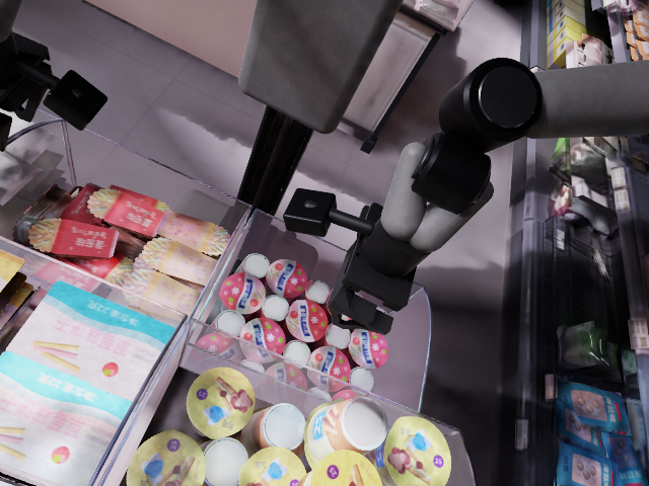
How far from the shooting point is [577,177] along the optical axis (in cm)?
185.4

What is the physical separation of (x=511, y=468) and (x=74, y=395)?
1.44 metres

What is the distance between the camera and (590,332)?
1.54 metres

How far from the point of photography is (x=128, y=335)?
432 millimetres

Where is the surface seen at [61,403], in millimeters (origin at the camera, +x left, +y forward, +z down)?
(223, 387, 136)

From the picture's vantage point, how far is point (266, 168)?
1.01 meters

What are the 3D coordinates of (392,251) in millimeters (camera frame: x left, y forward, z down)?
(-61, 408, 8)

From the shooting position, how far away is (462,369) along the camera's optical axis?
167.6cm

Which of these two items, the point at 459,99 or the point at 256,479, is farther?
the point at 256,479

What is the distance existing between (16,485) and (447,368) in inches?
57.86

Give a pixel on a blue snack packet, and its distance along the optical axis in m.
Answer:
[602,412], 1.455 m

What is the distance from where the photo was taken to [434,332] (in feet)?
5.62

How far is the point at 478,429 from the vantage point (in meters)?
1.58

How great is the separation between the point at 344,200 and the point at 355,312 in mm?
1469

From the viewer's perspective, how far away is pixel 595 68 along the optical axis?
36.3 cm

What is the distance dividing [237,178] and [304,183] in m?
0.27

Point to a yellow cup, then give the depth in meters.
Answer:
[227, 397], 0.481 meters

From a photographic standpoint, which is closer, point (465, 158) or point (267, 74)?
point (465, 158)

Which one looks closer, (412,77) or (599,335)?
(599,335)
